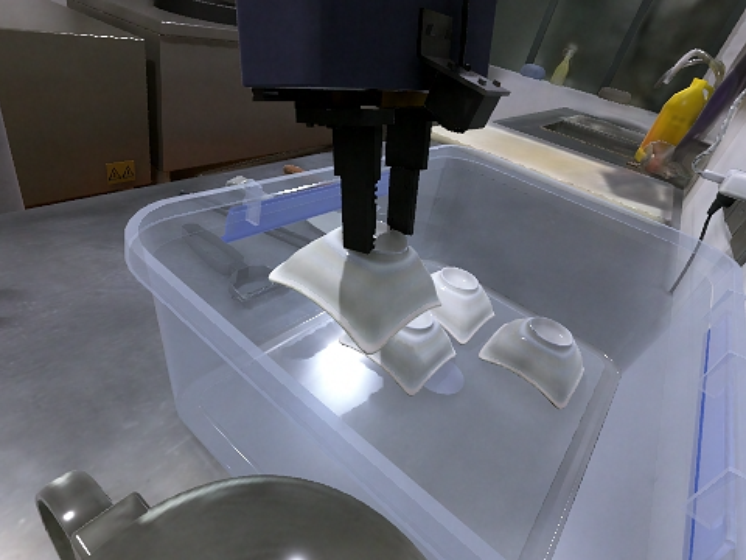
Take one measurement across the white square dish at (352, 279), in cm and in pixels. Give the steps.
Real size ≈ 6.8 cm
Opposite edges: (322, 236), (394, 335)
Size in the image = √((394 - 322)² + (335 - 236)²) = 122 px
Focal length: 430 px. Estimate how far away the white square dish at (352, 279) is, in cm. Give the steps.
Depth = focal length × real size / size in the image = 430 × 6.8 / 122 = 24.0 cm
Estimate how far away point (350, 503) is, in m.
0.127
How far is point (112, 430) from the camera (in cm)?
27.0
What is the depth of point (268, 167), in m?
0.694
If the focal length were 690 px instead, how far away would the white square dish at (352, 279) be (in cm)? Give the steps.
Depth = focal length × real size / size in the image = 690 × 6.8 / 122 = 38.5 cm
